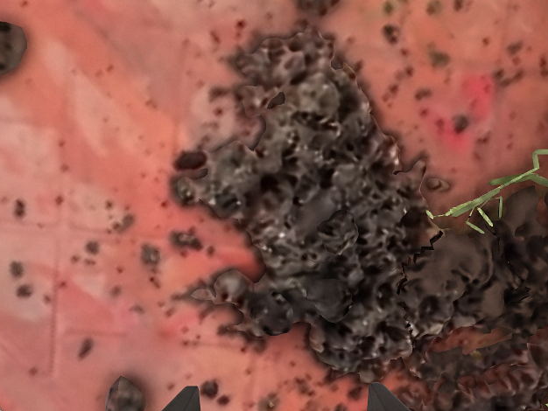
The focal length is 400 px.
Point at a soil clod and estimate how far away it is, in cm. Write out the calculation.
Position in the image: (129, 398)
Edge pixels: (106, 397), (145, 397)
Apparent size = 145 - 106 = 39 px
True size ≈ 1.7 cm
Distance = focal length × true size / apparent size = 400 × 1.7 / 39 = 17.4 cm
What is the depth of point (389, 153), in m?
0.175
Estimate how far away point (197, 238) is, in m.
0.184
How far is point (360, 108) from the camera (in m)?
0.173
